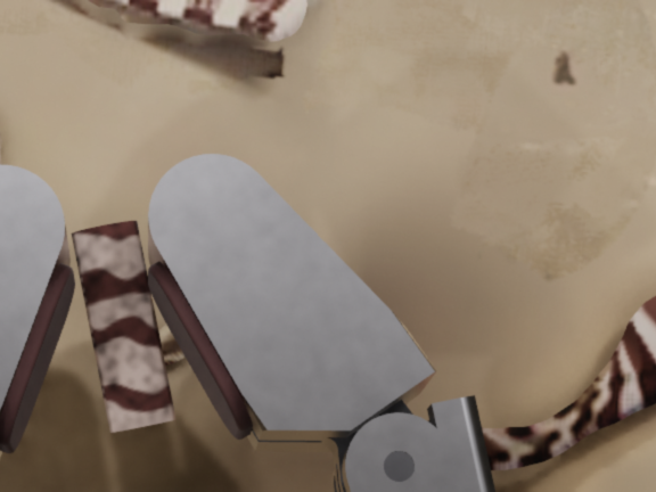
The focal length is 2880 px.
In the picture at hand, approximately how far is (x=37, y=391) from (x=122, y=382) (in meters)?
0.016

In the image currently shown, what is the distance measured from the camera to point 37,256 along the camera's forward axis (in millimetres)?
466

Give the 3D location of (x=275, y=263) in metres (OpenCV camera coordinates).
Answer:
(-0.009, 0.003, 0.468)

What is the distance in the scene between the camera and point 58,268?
471 mm

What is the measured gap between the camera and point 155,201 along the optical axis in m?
0.469

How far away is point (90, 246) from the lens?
0.498 metres

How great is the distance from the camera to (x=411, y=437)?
463 mm

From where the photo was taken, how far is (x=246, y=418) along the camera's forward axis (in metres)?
0.470

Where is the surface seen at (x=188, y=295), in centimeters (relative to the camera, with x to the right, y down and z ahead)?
(-2.3, 0.8, 46.7)

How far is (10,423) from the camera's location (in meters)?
0.465

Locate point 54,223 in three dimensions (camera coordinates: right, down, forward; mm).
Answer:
(-44, -4, 467)

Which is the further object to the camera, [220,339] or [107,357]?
[107,357]

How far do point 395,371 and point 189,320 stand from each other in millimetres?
34

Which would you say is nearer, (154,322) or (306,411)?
(306,411)

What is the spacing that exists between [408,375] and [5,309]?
0.066 m

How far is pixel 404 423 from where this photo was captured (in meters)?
0.464

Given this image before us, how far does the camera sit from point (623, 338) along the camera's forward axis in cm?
54.5

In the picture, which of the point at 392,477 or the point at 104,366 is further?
the point at 104,366

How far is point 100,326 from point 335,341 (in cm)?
5.0

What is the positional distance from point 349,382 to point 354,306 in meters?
0.012
